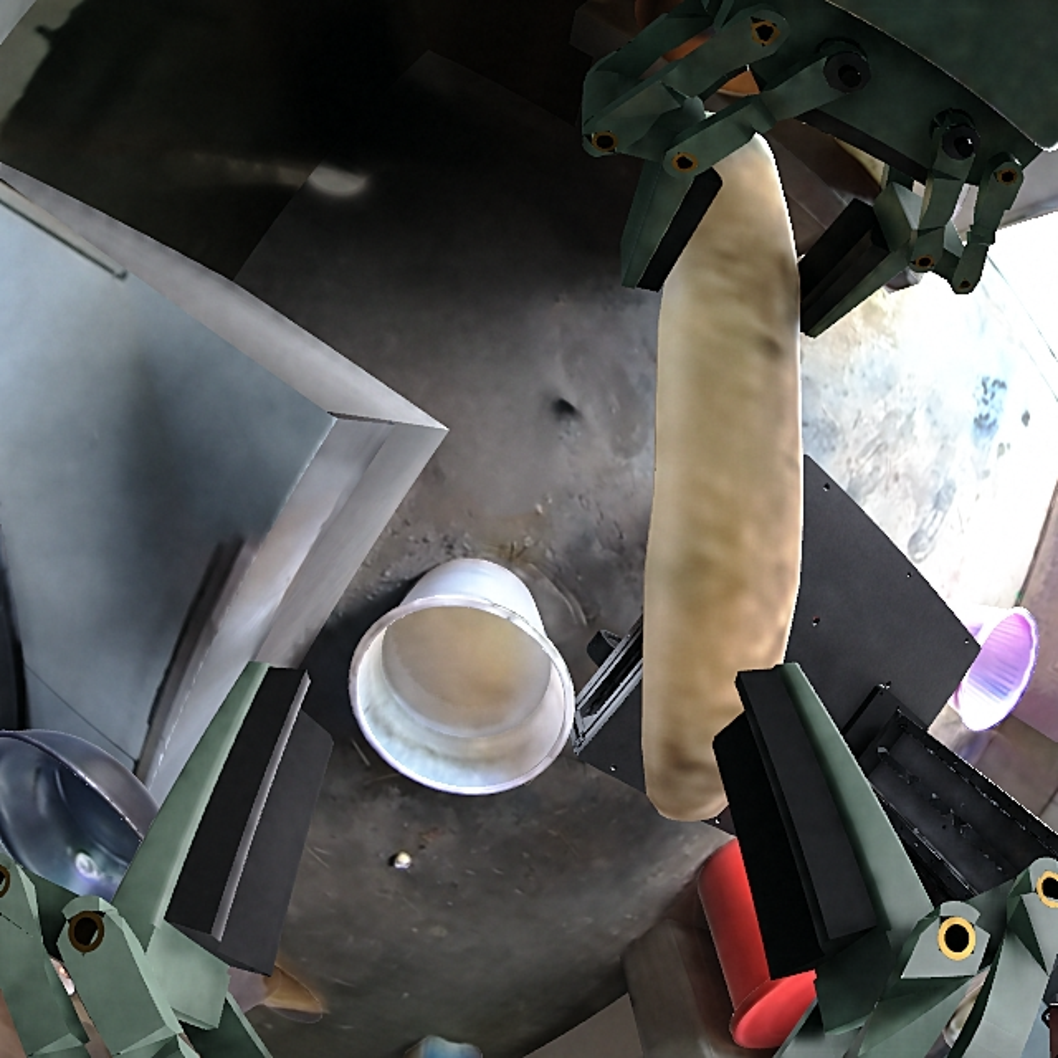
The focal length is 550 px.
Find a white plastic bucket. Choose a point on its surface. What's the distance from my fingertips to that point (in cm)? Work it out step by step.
Where the fingertips would meet: pixel (522, 665), depth ~ 10.5 cm
White plastic bucket: pixel (463, 716), depth ~ 88.7 cm
Ahead = object depth - fingertip depth = 88.7 - 10.5 = 78.2 cm
Right of the fingertips ~ -10.9 cm
Down from the fingertips ~ 29.1 cm
Distance = sqrt(ahead**2 + right**2 + down**2) = sqrt(78.2**2 + (-10.9)**2 + 29.1**2) = 84.1 cm
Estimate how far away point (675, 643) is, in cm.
13.9
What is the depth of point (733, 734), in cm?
9.3
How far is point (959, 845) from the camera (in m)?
0.490
